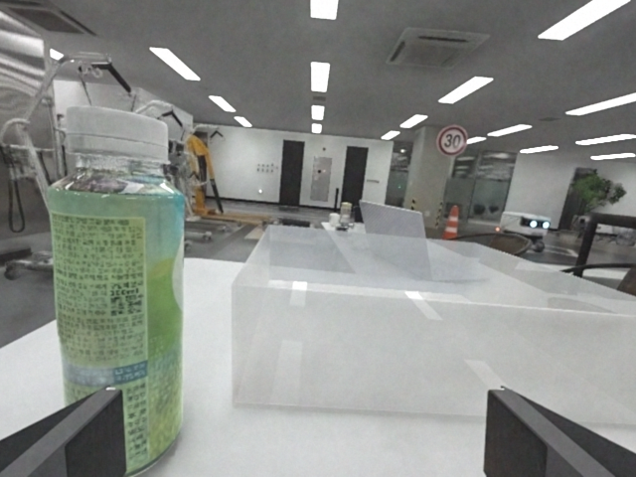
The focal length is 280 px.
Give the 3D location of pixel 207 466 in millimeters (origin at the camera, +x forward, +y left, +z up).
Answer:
(153, 63, -128)

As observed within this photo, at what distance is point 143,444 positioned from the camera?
0.14m

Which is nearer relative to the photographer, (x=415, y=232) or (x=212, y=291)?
(x=212, y=291)

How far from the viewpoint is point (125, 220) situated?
114mm

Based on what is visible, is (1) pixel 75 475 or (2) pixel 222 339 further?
(2) pixel 222 339

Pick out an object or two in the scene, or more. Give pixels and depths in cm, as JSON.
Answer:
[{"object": "white bin", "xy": [564, 349], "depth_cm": 20.2}, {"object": "white capped bottle", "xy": [103, 201], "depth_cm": 10.9}]

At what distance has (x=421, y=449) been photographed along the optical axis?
182 millimetres

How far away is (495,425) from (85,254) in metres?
0.16

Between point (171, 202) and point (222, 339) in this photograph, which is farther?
point (222, 339)

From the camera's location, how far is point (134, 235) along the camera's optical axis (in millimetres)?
117

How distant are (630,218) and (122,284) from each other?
1889 mm

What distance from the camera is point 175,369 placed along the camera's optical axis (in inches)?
5.89

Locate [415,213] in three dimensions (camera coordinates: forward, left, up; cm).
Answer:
(81.3, -27.7, 7.2)

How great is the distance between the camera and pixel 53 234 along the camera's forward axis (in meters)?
0.12

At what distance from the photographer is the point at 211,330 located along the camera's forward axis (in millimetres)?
288

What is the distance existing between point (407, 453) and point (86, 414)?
183mm

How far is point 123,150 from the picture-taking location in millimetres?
115

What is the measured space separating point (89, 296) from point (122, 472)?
0.228 feet
